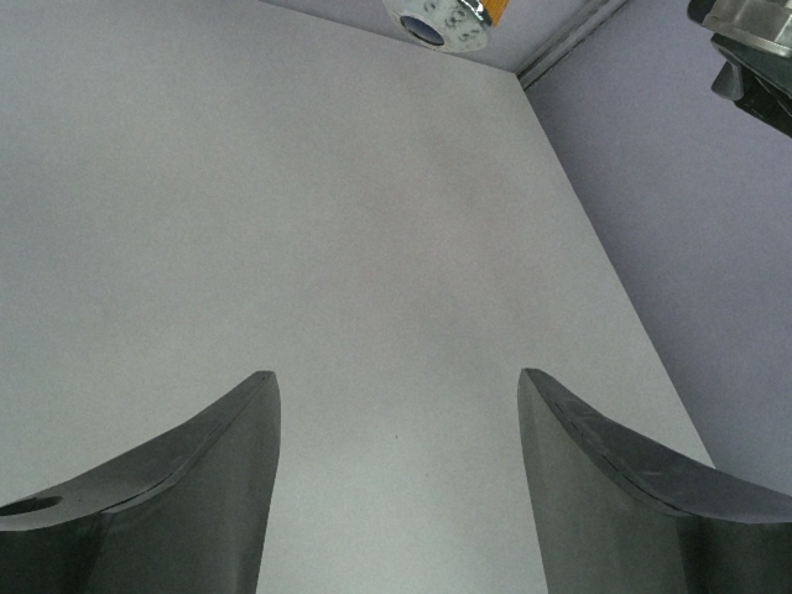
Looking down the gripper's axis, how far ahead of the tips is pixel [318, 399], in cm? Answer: 15.4
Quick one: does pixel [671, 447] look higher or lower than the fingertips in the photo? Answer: lower
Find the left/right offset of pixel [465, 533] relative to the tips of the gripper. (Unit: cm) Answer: 5.1 to the right
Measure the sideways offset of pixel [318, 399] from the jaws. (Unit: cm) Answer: 5.1 to the left
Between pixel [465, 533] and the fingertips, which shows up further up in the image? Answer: the fingertips
